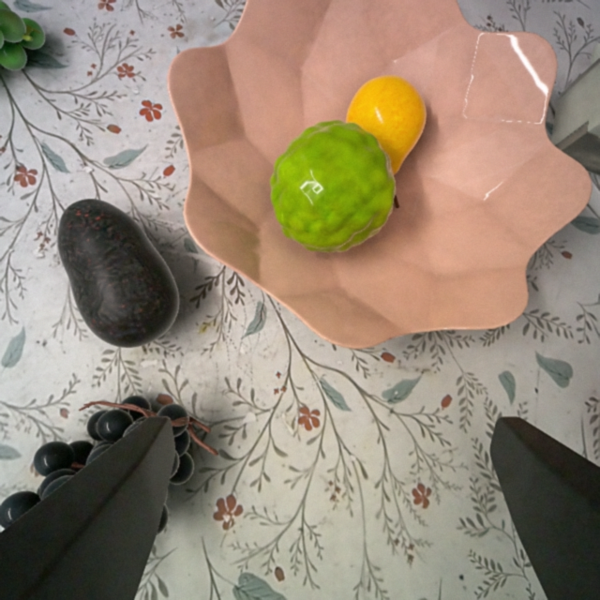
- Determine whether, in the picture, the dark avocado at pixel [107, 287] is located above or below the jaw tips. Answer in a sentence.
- The dark avocado at pixel [107, 287] appears above the jaw tips in the picture.
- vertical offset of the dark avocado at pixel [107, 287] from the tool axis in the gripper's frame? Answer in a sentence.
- The up/down offset of the dark avocado at pixel [107, 287] from the tool axis, in the gripper frame, is 2.1 cm down.
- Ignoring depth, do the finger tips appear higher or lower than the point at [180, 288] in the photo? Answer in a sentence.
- In the photo, the finger tips appear lower than the point at [180, 288].
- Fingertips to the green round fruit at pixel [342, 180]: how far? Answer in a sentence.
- The green round fruit at pixel [342, 180] is located 16.4 cm from the end effector's fingertips.
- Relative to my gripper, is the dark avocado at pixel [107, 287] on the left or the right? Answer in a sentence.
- Horizontally, the dark avocado at pixel [107, 287] is offset from the gripper to the left.
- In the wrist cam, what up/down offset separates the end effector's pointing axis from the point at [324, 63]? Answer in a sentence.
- In the wrist camera image, the vertical offset of the point at [324, 63] from the gripper's pointing line is 9.6 cm up.
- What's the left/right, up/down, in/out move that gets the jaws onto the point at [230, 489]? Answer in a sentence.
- The TCP reaches the point at [230, 489] after a tool-frame translation of 5.1 cm left, 15.4 cm down and 12.3 cm forward.
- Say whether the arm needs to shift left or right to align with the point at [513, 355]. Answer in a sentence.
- The point at [513, 355] is positioned to the gripper's right.
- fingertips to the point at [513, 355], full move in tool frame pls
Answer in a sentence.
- In the tool frame, the offset from the fingertips to the point at [513, 355] is 14.7 cm right, 9.6 cm down and 18.9 cm forward.
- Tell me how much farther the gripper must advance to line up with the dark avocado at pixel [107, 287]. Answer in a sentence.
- The along-axis distance from the fingertips to the dark avocado at pixel [107, 287] works out to 13.5 cm.
